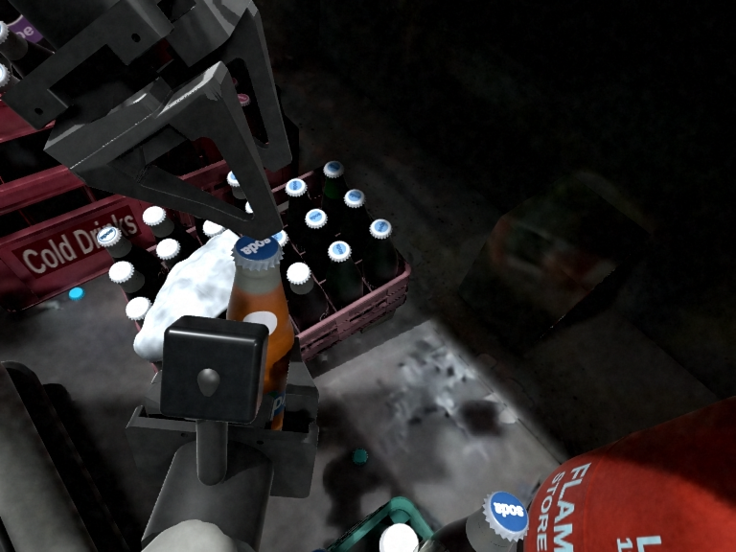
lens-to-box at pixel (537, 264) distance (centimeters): 65
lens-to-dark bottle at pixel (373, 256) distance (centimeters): 60
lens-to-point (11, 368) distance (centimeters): 55
